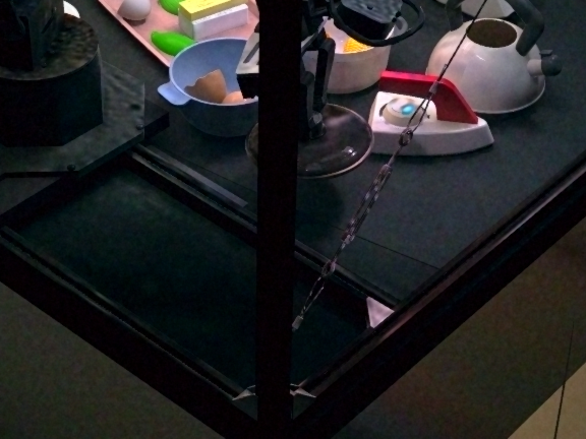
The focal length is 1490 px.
Input: If I'm looking through this camera, how far away is the spot at x=251, y=264 in metres? Round it. Digits only.
Output: 1.4
Input: distance camera the spot at x=198, y=403
Use metres. Round it. Digits only.
Output: 1.2
Input: Which of the spot at x=251, y=341 or the spot at x=468, y=160 is the shorter distance from the camera?
Output: spot at x=251, y=341
Input: Who is nearer to the camera, the spot at x=241, y=9 or the spot at x=57, y=307?
Output: spot at x=57, y=307
Input: Guess how far the spot at x=548, y=238 is from the lens. Use metres. Round it. Digits only.
Output: 1.4
Input: Based on this photo, what's the distance between the spot at x=548, y=238 and the spot at x=241, y=9 in metres? Round it. Digits only.
Output: 0.4
